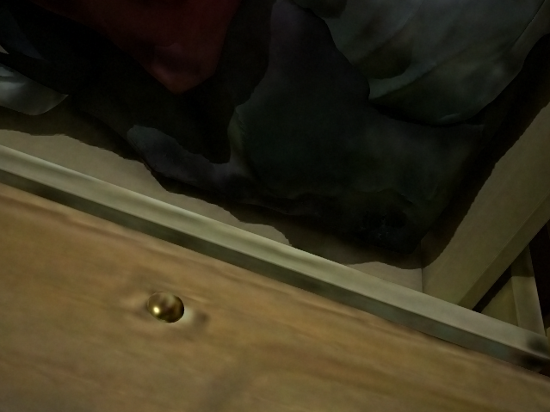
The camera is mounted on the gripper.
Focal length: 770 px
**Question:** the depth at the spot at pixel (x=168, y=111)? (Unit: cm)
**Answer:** 55.2

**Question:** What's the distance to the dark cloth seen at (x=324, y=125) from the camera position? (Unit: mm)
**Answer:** 502

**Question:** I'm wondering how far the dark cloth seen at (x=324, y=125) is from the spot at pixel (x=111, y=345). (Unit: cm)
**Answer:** 24.9

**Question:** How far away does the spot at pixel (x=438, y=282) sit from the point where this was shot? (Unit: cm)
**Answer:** 58.4

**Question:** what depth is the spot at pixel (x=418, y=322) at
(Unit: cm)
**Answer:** 46.9

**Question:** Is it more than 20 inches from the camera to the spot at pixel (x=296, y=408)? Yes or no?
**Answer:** No.

